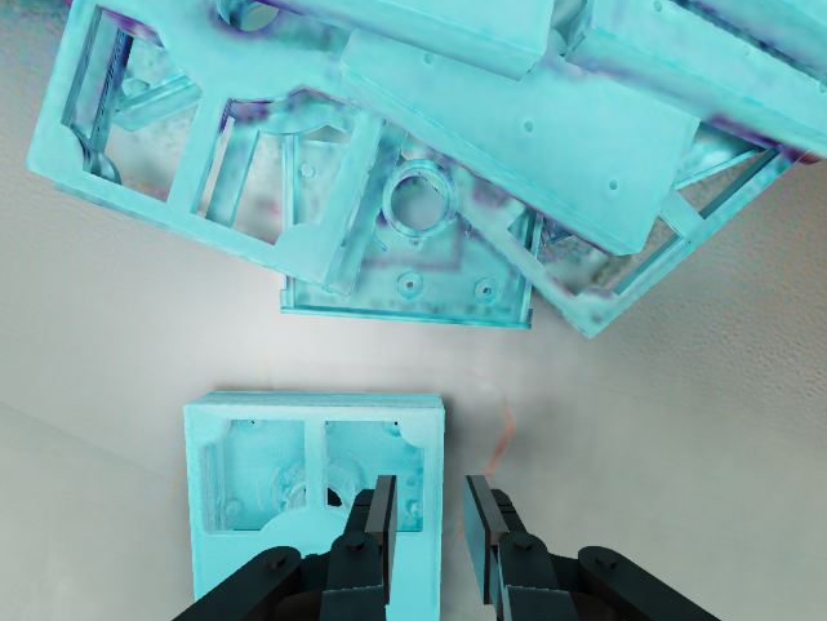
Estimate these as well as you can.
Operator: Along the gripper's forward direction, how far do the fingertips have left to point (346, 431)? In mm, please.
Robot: 29 millimetres forward.
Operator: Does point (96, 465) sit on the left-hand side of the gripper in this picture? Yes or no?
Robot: Yes
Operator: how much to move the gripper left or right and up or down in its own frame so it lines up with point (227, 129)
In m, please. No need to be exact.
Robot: The gripper should go 0.08 metres to the left and 0.14 metres up.
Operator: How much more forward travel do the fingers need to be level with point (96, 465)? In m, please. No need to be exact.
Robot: Looks like 0.03 metres.
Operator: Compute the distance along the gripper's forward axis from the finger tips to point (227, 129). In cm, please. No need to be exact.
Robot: About 3 centimetres, forward only.
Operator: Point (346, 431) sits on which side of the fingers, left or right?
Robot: The answer is left.
